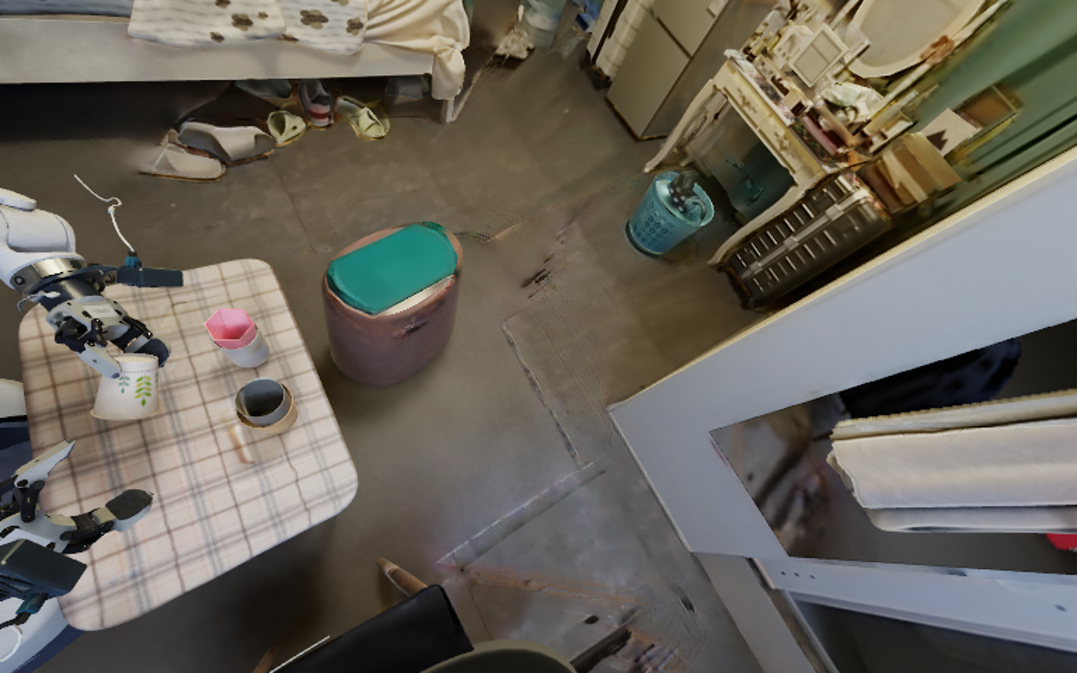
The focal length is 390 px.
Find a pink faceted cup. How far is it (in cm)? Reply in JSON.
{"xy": [239, 324], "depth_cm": 75.2}
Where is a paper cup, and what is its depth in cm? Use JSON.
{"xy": [140, 383], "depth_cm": 55.9}
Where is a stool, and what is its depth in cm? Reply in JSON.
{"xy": [382, 354], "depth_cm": 113.3}
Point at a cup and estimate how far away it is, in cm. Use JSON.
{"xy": [258, 348], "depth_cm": 75.5}
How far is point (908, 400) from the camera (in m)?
0.74
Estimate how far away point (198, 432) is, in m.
0.72
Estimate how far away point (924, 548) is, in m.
0.80
